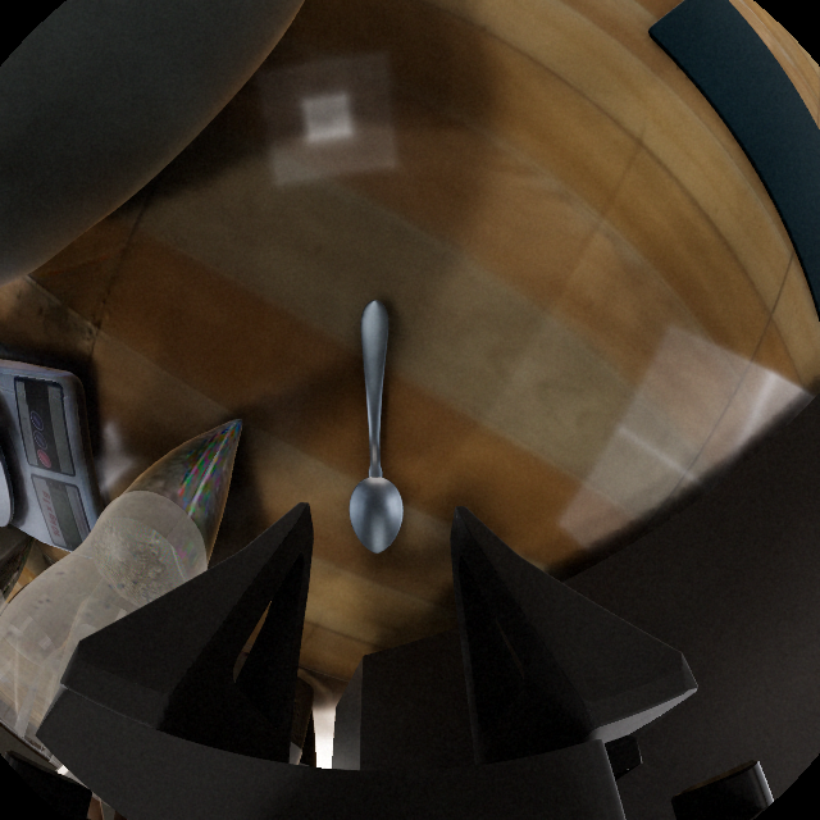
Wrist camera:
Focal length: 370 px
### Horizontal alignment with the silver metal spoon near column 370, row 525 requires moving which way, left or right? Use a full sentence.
With respect to the fingers, the silver metal spoon near column 370, row 525 is located on the left.

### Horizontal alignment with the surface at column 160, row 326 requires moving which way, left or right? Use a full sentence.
With respect to the fingers, the surface at column 160, row 326 is located on the left.

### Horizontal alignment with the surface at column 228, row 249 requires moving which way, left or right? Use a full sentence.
With respect to the fingers, the surface at column 228, row 249 is located on the left.

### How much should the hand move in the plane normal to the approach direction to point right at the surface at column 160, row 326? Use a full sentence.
The alignment correction needed for the surface at column 160, row 326 in the gripper's own frame is 4.9 inches to the left and 1.7 inches up.

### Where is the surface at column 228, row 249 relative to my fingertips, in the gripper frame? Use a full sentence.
The fingertips will meet the surface at column 228, row 249 after a gripper-frame move of 3.1 inches to the left, 3.1 inches up and 4.0 inches forward.

